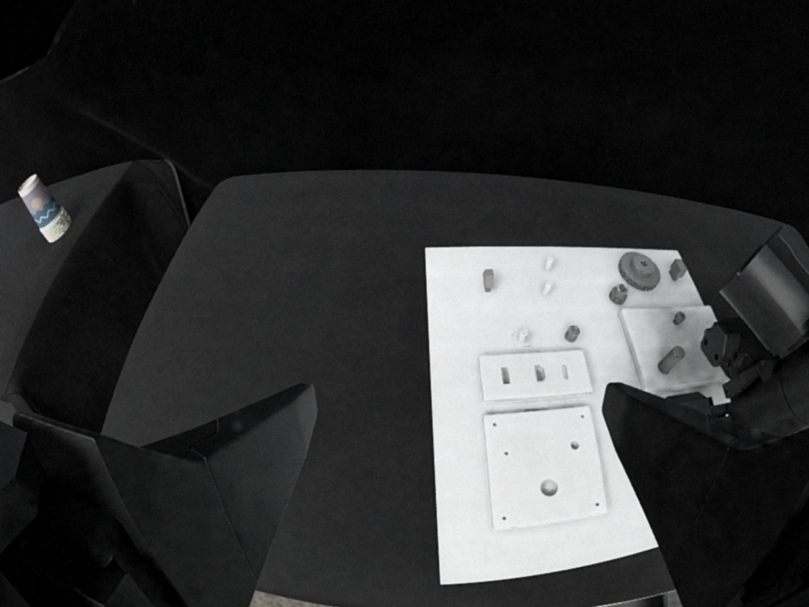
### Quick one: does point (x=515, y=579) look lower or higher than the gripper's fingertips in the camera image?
lower

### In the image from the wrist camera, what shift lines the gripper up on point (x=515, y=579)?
right by 64 millimeters, down by 253 millimeters

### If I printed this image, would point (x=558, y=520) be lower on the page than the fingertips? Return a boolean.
true

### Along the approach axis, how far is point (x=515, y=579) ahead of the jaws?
108 millimeters

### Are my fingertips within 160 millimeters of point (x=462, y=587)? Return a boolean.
false

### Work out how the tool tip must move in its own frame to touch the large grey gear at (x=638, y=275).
right by 259 millimeters, down by 25 millimeters, forward by 358 millimeters

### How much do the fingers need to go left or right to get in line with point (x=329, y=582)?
left by 102 millimeters

